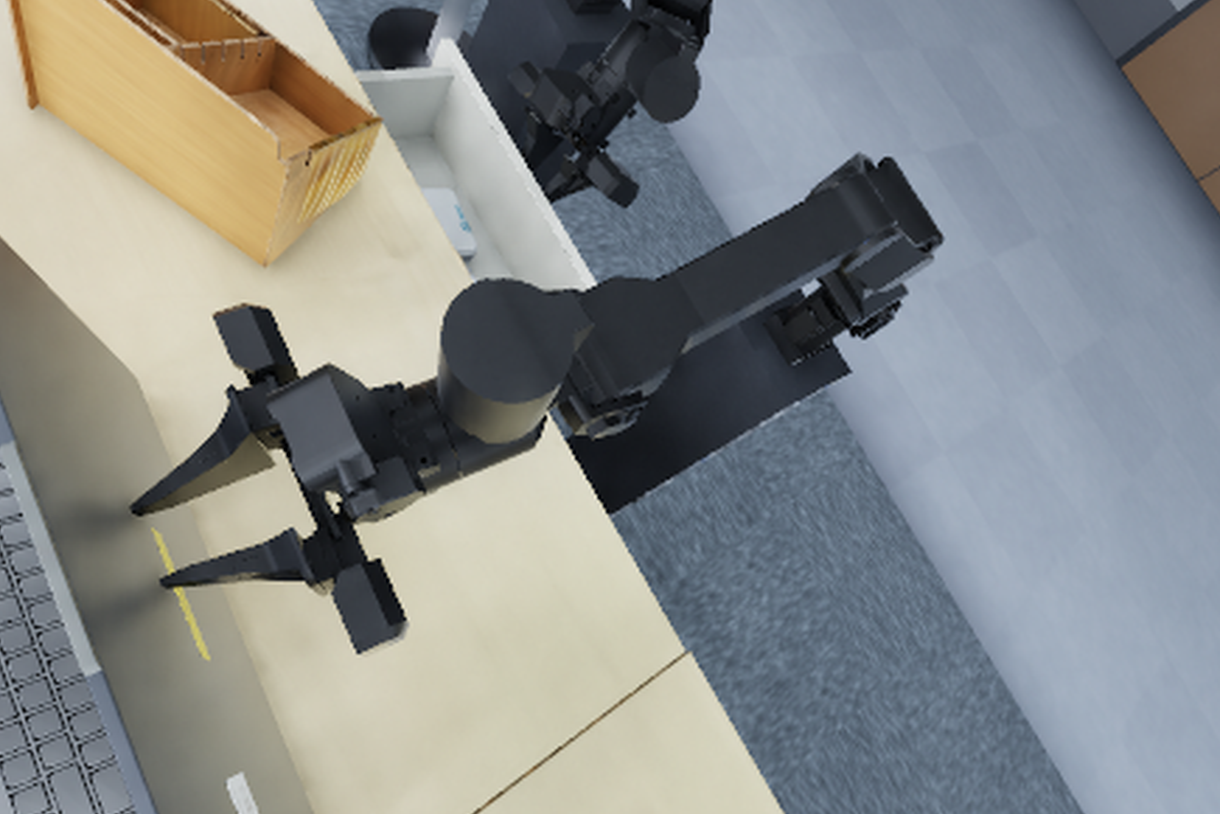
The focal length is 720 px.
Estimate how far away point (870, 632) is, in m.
1.834
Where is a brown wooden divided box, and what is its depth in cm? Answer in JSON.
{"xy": [206, 60], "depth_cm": 51.9}
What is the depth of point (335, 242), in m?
0.630
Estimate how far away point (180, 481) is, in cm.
35.6
